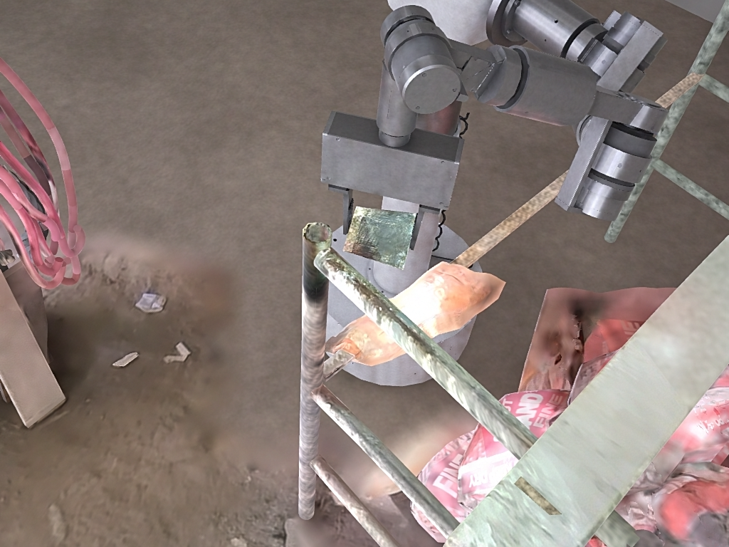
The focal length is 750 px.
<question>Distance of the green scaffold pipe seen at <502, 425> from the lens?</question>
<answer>96.4 cm</answer>
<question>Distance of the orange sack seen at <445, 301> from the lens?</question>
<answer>156.2 cm</answer>
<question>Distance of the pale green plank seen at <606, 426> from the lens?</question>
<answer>91.7 cm</answer>
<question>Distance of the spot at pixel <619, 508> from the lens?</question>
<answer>167.4 cm</answer>
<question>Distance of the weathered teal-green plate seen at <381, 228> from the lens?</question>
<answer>103.7 cm</answer>
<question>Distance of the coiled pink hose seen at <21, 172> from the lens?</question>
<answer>147.7 cm</answer>
